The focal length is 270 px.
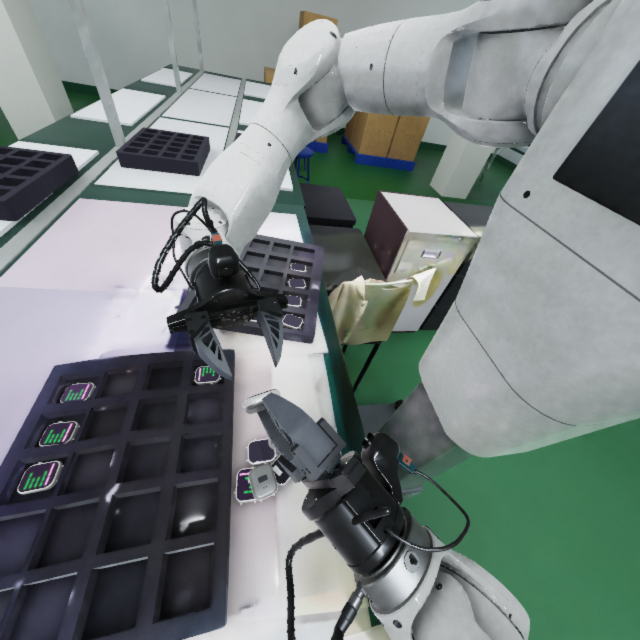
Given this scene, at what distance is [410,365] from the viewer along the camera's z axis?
1622mm

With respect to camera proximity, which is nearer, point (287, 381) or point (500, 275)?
point (500, 275)

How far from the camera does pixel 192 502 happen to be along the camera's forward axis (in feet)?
1.267

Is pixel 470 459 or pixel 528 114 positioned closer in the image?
pixel 528 114

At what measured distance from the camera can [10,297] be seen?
1.964ft

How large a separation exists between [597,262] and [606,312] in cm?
3.2

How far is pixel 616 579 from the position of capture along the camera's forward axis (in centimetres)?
105.8

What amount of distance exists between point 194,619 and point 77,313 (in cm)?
61.1

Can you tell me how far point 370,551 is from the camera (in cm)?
22.0

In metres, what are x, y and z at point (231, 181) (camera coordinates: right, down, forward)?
(-0.131, -0.204, 0.397)

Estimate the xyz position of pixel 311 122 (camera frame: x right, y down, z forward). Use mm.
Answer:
(-14, -326, 444)

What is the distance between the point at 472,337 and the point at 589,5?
26.7 centimetres

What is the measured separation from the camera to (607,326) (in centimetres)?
16.5

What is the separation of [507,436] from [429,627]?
16.7cm

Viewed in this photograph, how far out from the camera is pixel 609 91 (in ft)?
0.532

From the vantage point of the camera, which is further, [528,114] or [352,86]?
[352,86]

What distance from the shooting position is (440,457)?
0.392m
